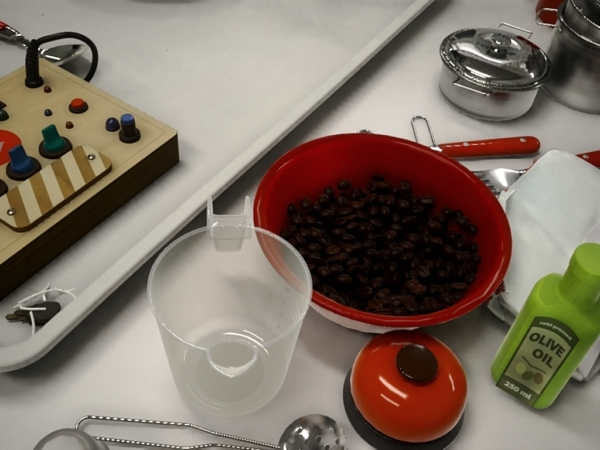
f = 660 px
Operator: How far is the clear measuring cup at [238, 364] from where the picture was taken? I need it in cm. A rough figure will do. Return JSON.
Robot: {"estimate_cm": 40}
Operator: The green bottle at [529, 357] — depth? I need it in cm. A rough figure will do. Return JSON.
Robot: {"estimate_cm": 37}
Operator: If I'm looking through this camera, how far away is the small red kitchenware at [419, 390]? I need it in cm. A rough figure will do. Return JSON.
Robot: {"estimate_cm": 35}
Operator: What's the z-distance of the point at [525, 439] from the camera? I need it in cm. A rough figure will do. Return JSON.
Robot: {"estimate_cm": 38}
